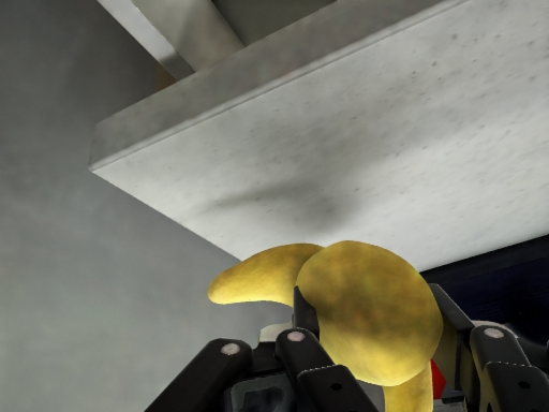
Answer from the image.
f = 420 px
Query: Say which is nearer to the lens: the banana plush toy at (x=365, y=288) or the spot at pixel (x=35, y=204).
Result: The banana plush toy at (x=365, y=288).
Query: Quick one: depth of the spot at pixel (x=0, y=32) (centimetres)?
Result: Around 28 centimetres.
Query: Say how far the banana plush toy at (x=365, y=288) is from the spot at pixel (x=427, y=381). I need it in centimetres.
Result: Around 7 centimetres.
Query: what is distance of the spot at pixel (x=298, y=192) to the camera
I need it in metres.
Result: Around 0.25 metres.
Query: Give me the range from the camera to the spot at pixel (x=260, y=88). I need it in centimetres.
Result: Around 17 centimetres.
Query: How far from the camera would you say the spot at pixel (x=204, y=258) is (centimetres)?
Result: Around 41 centimetres.
